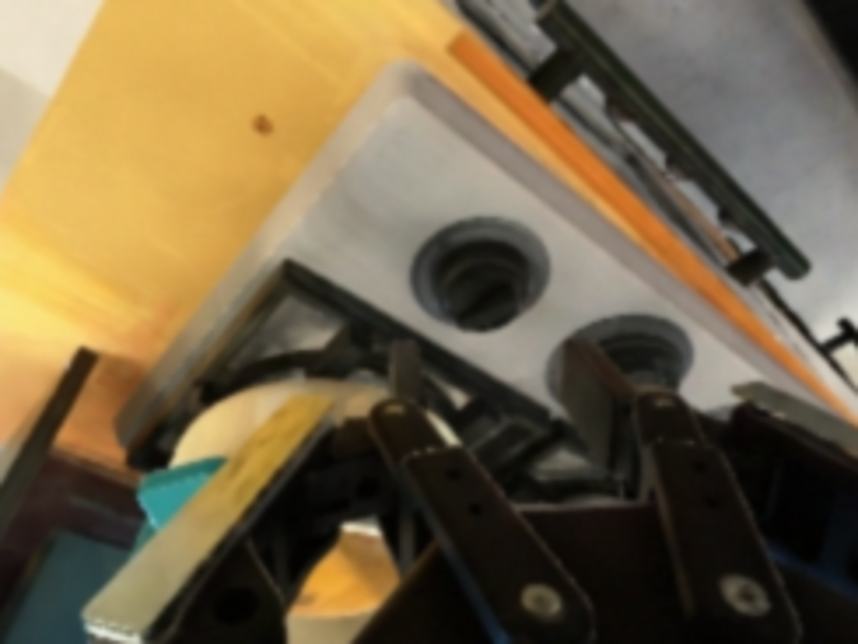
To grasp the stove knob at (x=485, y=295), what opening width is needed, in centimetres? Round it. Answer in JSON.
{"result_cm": 4}
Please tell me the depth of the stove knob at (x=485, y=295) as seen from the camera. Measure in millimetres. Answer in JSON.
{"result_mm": 195}
